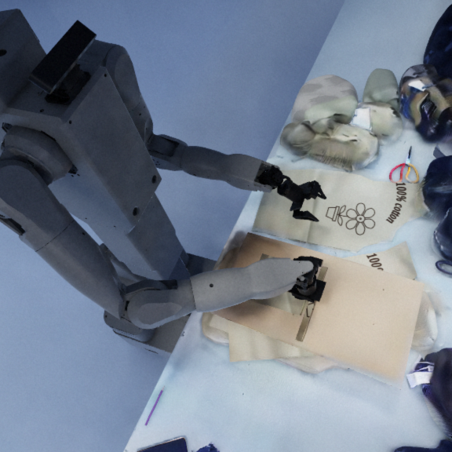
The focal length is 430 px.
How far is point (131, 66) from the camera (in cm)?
119.8
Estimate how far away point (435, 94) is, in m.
1.734
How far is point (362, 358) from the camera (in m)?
1.272
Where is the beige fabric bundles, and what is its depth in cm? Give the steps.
Position in the image: (338, 136)
Endpoints: (283, 130), (378, 154)
Size in the image = √((378 - 283)² + (154 - 130)²) = 98 px
Physical size ≈ 40.4 cm
Depth = focal length · physical size / size in the image = 430 · 40.4 / 98 = 177.3 cm
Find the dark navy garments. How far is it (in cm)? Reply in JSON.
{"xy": [428, 59], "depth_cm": 191.5}
